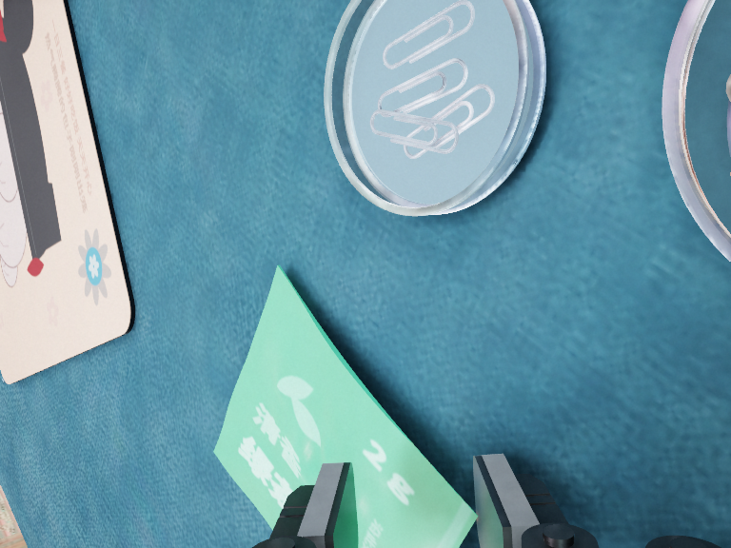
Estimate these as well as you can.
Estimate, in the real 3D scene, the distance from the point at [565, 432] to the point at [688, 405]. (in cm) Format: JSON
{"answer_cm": 2.7}
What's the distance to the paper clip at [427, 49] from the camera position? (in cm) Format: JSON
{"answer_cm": 14.8}
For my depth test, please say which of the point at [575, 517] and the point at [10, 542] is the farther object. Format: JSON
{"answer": "point at [10, 542]"}
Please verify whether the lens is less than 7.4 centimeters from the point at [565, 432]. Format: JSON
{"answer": false}
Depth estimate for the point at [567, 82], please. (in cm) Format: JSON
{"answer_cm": 13.0}
